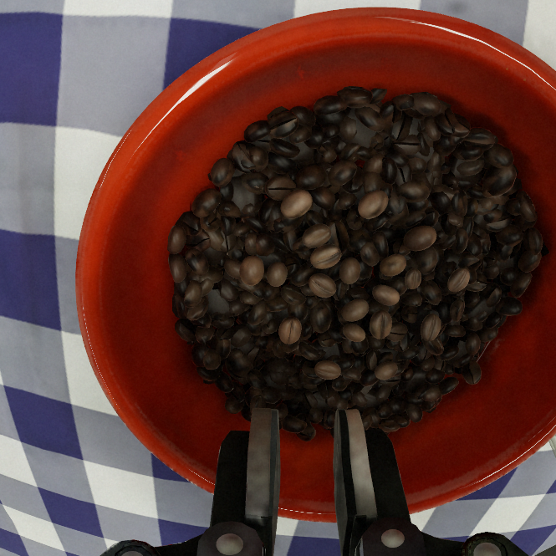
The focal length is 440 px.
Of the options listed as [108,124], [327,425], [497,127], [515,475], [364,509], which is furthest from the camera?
[515,475]

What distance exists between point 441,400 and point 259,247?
0.097 meters

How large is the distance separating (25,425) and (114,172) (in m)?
0.188

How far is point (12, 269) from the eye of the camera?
167 mm

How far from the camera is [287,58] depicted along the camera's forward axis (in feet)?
0.277

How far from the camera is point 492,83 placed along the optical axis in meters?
0.090

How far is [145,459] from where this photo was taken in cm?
21.2

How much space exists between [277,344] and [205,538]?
8.3 cm

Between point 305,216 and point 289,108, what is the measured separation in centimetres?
3.4

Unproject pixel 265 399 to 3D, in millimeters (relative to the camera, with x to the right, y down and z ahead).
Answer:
(-5, 44, 158)

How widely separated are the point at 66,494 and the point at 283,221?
22.7 centimetres

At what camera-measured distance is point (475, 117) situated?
11.5 cm

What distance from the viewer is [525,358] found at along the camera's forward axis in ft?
0.472

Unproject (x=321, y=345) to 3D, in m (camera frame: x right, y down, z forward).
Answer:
(0.015, 0.024, 0.154)

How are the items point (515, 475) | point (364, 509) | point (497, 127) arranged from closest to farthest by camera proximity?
point (364, 509) < point (497, 127) < point (515, 475)

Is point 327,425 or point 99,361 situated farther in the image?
point 327,425

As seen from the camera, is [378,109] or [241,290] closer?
[378,109]

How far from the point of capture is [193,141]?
0.108 meters

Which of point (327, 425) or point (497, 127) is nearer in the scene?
point (497, 127)

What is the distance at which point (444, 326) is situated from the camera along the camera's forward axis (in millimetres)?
152

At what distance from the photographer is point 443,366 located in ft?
0.526

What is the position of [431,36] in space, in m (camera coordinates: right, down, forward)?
(0.032, -0.050, 0.078)

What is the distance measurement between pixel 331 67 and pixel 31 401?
0.209 meters
